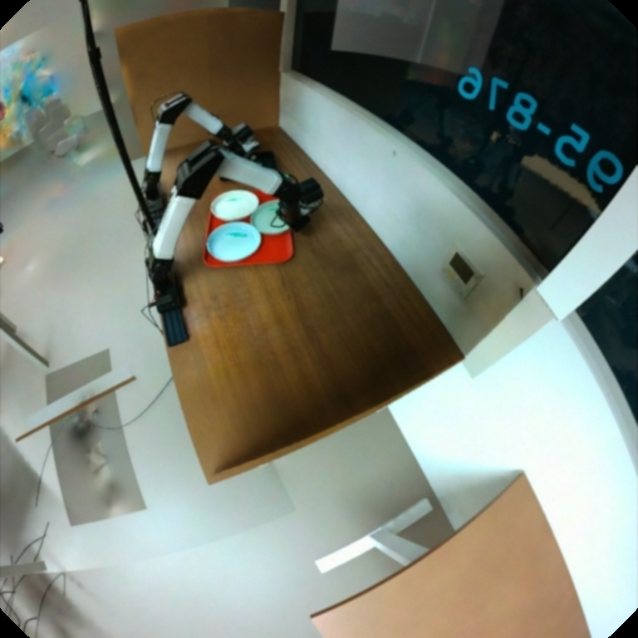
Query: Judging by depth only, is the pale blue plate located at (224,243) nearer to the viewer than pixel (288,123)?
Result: yes
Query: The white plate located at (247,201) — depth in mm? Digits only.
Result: 1094
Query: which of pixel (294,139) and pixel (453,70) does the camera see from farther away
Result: pixel (294,139)
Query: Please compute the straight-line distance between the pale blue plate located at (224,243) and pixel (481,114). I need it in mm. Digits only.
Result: 873
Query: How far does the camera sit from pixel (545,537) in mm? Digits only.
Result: 542
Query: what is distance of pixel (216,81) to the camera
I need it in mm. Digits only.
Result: 1135
